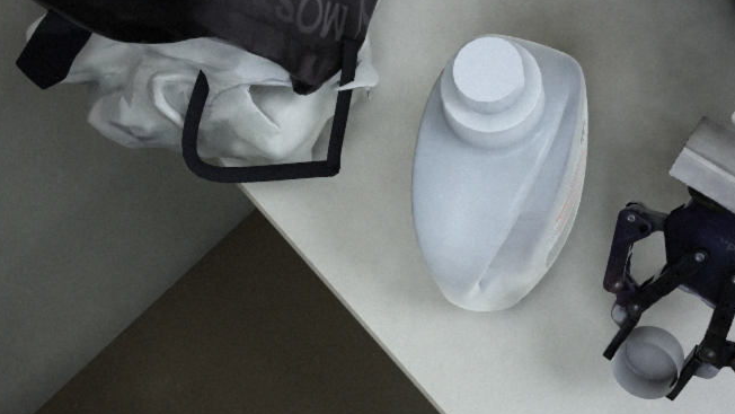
the spot at pixel (x=312, y=387) rearward offset from the spot at pixel (x=345, y=62) (mm) = 1019
the spot at pixel (x=568, y=398) to the white laundry detergent bottle at (x=513, y=124) straight line (mm) = 312
the spot at pixel (x=572, y=103) z-depth (mm) = 546
range to the spot at pixel (x=568, y=398) (mm) = 716
